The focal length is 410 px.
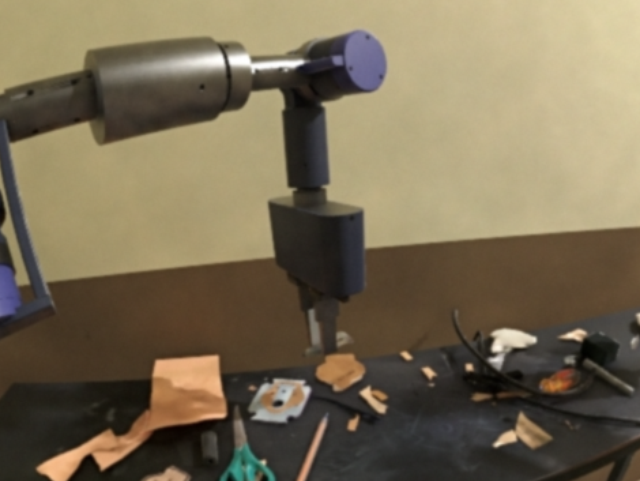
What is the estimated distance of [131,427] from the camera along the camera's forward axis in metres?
0.49

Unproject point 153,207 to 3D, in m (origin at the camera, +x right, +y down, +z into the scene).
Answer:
(-0.273, -0.056, 0.634)

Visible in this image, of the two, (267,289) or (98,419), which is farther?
(267,289)

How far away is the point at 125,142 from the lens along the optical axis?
0.60m

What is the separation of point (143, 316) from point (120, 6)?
0.53 meters

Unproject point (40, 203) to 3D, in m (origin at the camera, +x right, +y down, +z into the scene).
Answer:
(-0.493, -0.073, 0.606)

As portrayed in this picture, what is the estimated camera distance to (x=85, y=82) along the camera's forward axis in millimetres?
233

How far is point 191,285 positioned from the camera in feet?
2.21

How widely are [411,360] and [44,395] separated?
0.63 meters

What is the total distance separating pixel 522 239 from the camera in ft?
2.35

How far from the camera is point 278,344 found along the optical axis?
717 mm

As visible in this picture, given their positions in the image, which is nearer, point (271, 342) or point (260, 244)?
point (260, 244)

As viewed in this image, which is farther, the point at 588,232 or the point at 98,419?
the point at 588,232

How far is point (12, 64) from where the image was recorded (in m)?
0.54

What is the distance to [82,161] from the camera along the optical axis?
60.0cm

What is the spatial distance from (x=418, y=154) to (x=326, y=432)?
453 mm

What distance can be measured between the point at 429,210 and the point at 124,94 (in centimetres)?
54.8
